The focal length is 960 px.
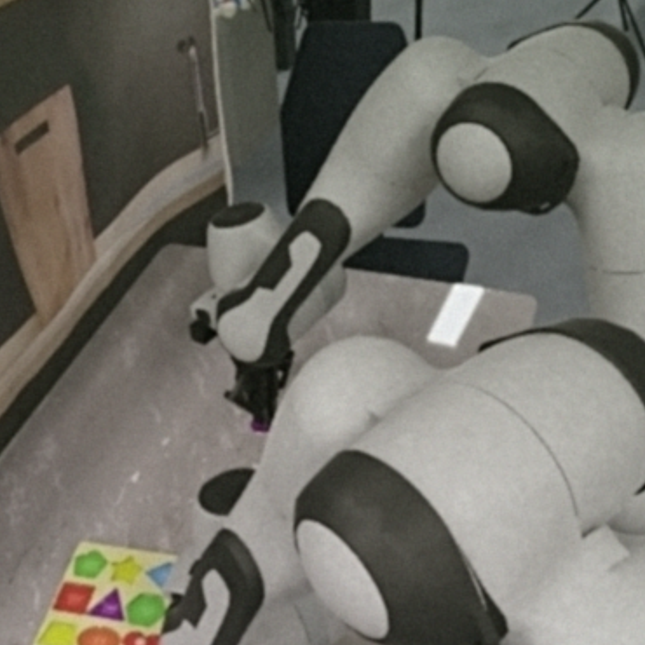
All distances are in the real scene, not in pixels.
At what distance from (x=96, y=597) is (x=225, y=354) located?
51.3cm

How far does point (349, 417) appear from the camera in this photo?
1.770 feet

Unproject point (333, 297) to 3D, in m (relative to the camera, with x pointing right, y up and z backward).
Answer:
(0.011, 0.028, -1.169)

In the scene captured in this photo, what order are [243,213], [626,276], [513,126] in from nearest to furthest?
[513,126]
[626,276]
[243,213]

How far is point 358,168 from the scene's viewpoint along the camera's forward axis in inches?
37.89

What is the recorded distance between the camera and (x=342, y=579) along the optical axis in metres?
0.440

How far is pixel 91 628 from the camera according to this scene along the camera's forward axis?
117.1 centimetres

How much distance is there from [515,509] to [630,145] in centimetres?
45.1

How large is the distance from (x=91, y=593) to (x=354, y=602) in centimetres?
87.1

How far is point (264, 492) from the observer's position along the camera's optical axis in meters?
0.628

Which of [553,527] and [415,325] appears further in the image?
[415,325]

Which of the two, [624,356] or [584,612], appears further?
[624,356]

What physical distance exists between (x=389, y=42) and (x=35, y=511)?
3.944ft

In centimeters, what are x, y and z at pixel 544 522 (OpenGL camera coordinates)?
(10.2, -9.3, -45.4)

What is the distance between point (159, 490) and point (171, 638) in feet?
1.976

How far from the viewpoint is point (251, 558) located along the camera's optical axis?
0.642 meters

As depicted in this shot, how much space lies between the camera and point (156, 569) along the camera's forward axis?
1.245m

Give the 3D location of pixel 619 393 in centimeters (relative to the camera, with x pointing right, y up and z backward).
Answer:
(14.3, -3.6, -49.0)

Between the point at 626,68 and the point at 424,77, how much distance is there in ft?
0.546

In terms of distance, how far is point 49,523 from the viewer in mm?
1320

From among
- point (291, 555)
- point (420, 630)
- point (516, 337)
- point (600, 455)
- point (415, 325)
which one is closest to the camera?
point (420, 630)

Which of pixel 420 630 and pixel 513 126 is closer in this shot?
pixel 420 630

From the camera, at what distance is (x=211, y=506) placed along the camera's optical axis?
0.835m
